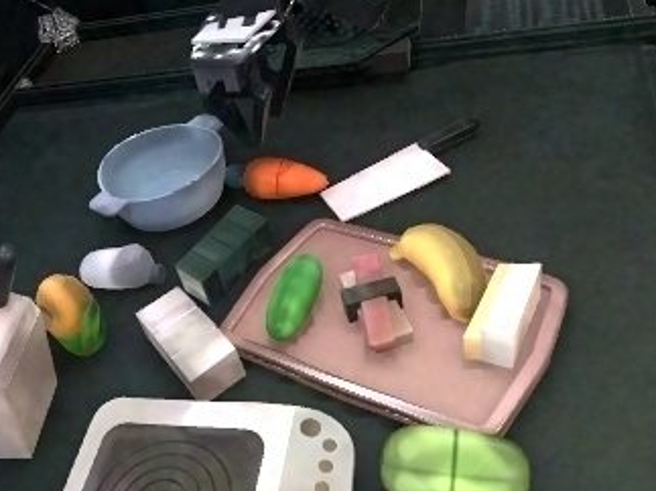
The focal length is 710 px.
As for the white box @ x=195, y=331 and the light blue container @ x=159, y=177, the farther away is the light blue container.
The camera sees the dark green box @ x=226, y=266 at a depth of 22.9 inches.
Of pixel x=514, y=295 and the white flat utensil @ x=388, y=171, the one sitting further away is the white flat utensil @ x=388, y=171.
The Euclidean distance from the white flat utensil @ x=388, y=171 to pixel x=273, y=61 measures 8.4 inches.
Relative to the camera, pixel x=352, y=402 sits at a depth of 19.2 inches.
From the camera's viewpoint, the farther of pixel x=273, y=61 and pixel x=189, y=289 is pixel x=273, y=61.
